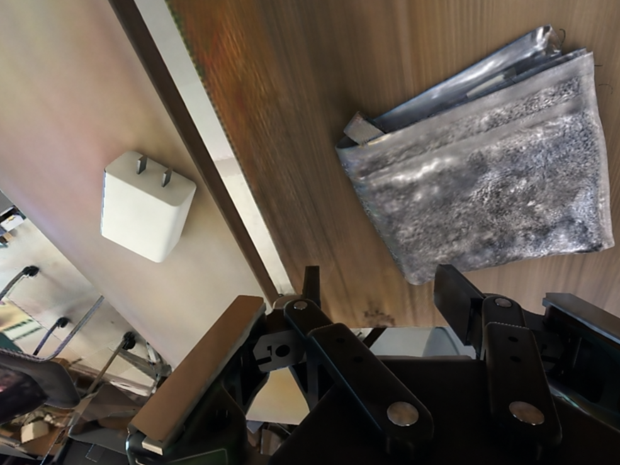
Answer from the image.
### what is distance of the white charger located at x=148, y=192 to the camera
15.4cm.

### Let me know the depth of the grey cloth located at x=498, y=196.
26.2cm.

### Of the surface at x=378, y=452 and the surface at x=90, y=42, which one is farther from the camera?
The surface at x=90, y=42.

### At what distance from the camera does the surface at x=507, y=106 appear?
22.3cm.

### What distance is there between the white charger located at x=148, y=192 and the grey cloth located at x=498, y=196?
25.2cm.

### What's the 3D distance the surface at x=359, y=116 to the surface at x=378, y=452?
21.3cm.

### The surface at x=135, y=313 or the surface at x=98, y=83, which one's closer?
The surface at x=98, y=83.

